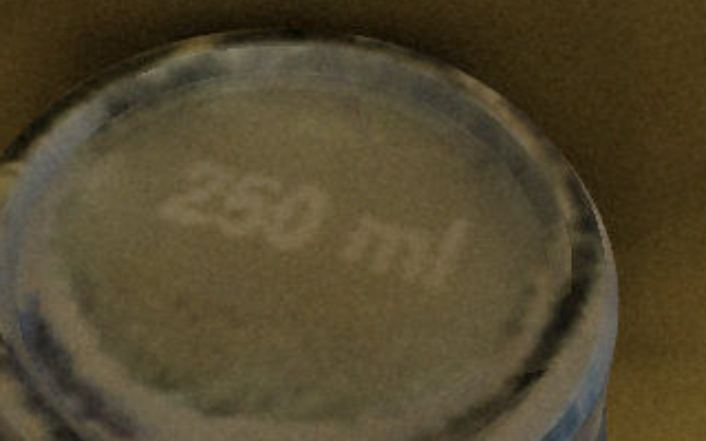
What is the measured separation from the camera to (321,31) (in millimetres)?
101

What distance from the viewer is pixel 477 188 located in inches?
3.67

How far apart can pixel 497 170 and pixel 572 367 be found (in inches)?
0.78

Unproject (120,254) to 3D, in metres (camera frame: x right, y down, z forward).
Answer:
(-0.017, 0.002, 0.087)

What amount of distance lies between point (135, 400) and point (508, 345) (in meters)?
0.026

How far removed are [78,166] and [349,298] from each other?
0.024m

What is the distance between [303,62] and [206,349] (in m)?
0.029

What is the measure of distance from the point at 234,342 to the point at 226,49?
2.8 centimetres

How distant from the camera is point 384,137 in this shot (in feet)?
0.316

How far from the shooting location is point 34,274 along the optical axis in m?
0.086

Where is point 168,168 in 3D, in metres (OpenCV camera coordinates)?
(-0.014, -0.004, 0.093)

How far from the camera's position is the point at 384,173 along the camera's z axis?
94mm

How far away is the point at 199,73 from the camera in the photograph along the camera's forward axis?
99 millimetres

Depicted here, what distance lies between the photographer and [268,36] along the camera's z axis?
3.96 inches

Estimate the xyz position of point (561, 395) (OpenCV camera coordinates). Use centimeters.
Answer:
(1.3, 1.1, 7.8)

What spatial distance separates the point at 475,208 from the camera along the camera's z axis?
9.2cm

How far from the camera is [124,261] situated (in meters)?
0.087
